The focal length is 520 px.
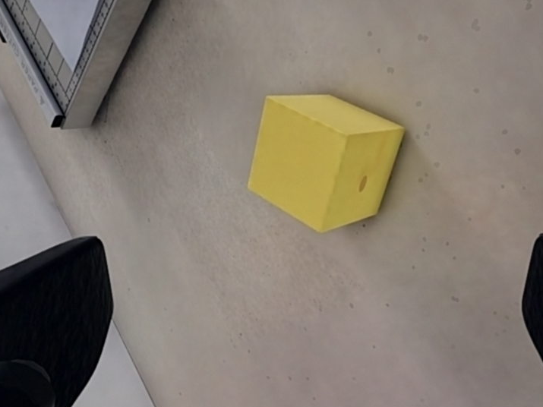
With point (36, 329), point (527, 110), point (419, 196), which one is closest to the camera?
point (36, 329)

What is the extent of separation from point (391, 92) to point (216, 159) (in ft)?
0.554

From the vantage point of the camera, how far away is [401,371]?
0.342m

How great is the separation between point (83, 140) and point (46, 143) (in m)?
0.086

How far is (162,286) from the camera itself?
0.519m

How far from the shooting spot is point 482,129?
278 mm

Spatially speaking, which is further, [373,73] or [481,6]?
[373,73]

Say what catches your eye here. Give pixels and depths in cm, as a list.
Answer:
- yellow cube (311,159): 28.5 cm

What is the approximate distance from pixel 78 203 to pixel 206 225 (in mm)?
219

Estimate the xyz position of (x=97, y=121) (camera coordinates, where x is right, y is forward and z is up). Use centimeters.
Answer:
(-17.4, 54.4, 8.2)

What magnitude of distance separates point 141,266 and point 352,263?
26.4 cm

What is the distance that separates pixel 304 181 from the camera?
0.292 metres

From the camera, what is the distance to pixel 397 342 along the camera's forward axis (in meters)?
0.340

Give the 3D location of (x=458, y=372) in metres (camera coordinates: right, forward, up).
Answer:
(0.116, 0.313, -0.105)

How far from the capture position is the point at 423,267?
1.041ft

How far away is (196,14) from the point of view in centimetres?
41.7

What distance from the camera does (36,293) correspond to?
9.2cm

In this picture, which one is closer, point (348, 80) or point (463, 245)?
point (463, 245)
